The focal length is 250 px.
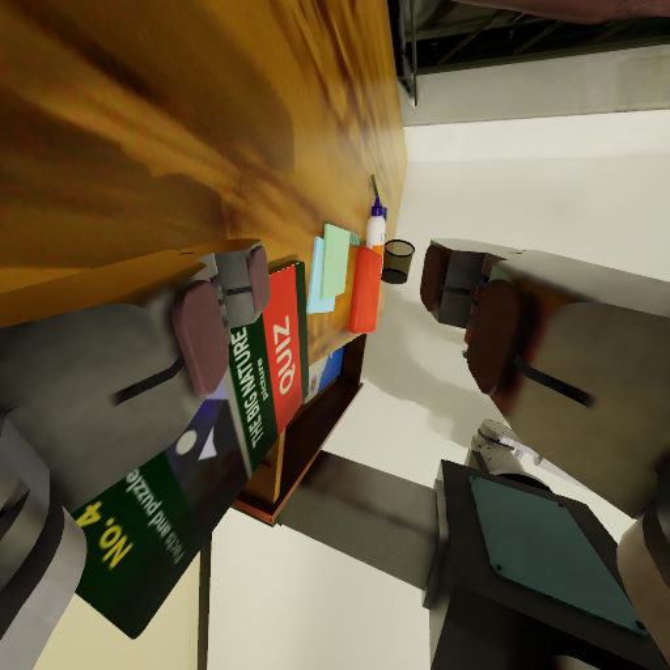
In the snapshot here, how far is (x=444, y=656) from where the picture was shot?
0.360 meters

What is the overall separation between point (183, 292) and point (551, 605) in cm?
55.3

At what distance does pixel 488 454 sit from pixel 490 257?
81.5cm

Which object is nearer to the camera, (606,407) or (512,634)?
(606,407)

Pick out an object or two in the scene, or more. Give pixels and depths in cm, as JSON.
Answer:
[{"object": "red glasses case", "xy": [368, 314], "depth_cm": 50.1}]

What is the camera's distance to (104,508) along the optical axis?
0.389 ft

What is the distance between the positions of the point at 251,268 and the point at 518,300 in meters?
0.097

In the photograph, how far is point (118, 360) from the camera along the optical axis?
47mm

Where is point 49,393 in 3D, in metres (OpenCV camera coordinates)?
(-0.045, 0.009, 0.040)

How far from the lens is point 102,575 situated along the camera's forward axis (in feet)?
0.406

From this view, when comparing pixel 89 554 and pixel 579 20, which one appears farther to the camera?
pixel 579 20

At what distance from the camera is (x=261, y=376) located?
0.735ft

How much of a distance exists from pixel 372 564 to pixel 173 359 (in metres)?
0.602

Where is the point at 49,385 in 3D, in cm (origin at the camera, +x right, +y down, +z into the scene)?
(-4.5, 0.8, 4.0)

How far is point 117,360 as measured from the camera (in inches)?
1.83

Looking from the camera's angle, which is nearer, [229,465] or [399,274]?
[229,465]

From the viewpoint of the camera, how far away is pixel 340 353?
0.898 meters

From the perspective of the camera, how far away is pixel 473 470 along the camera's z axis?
0.573 metres
